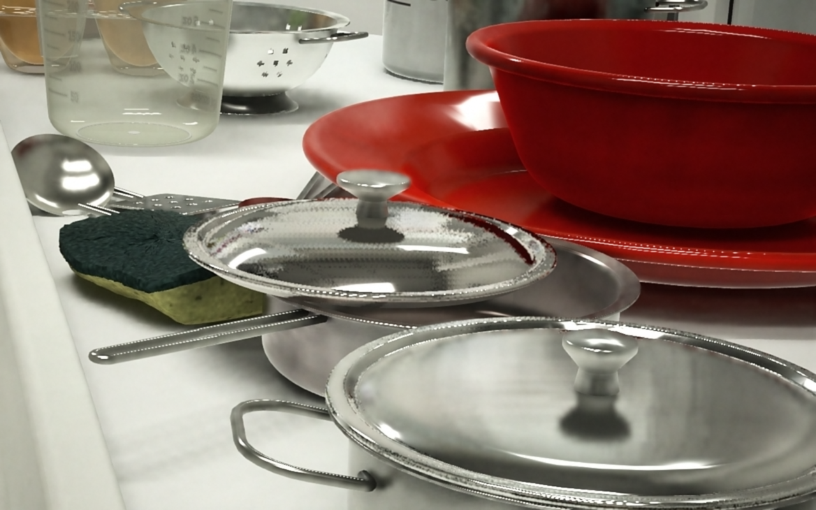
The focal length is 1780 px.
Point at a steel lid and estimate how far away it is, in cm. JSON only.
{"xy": [273, 260], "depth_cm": 43.0}
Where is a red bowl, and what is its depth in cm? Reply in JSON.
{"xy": [623, 117], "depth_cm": 56.9}
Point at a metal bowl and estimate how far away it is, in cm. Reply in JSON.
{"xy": [256, 26], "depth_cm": 82.8}
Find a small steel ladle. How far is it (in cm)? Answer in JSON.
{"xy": [83, 173], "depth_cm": 61.2}
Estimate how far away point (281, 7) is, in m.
0.826
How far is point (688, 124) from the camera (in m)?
0.563
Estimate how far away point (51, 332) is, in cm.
38.6
